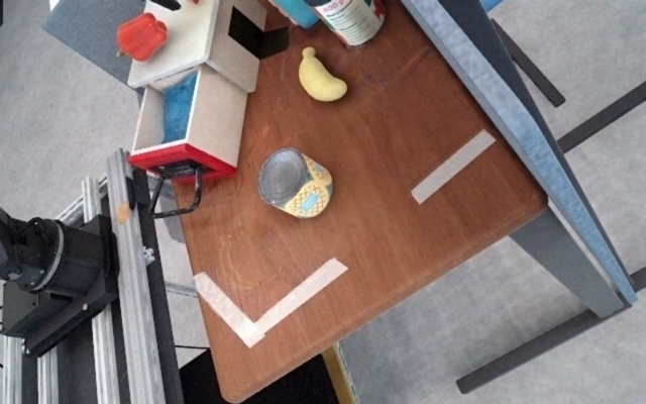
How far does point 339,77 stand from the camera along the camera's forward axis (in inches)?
24.62

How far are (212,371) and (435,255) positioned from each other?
525 millimetres

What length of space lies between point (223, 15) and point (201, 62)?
0.268 ft

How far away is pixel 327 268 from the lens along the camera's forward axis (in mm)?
549

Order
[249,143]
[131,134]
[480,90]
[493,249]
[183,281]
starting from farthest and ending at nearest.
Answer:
[131,134]
[183,281]
[493,249]
[249,143]
[480,90]

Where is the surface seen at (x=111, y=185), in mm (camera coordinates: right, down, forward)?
(-333, -26, 820)

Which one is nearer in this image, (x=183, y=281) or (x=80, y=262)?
(x=80, y=262)

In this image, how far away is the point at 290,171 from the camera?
552mm

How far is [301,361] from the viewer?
54.6 centimetres

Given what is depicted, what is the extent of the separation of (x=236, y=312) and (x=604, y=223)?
78.6 centimetres

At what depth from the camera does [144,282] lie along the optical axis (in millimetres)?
719

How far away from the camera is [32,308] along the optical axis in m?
0.73

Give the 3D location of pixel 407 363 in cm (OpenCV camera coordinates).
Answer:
(18.9, 36.2, 116.9)

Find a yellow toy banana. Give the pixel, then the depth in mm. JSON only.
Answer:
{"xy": [333, 89], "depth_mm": 593}

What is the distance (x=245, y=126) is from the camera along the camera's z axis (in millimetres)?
696

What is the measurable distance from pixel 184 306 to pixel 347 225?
4.002 feet

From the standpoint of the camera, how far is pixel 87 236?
731 millimetres

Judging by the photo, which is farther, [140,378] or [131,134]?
[131,134]

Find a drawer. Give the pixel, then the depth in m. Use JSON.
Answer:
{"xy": [223, 131], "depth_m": 0.667}
